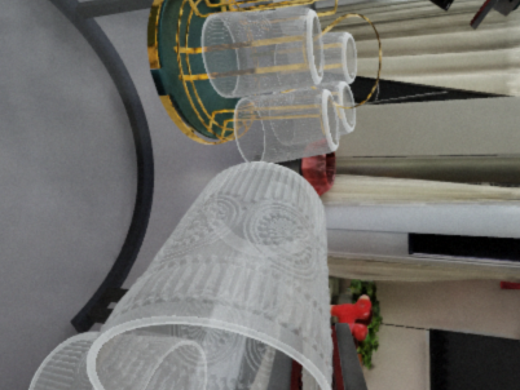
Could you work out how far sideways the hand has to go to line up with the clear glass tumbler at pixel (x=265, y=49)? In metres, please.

0.040 meters left.

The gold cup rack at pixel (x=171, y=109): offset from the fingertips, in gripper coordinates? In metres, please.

0.150 meters left, 0.125 meters up, 0.236 meters forward.

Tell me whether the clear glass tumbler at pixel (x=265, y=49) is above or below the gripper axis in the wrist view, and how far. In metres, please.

0.166 meters up.

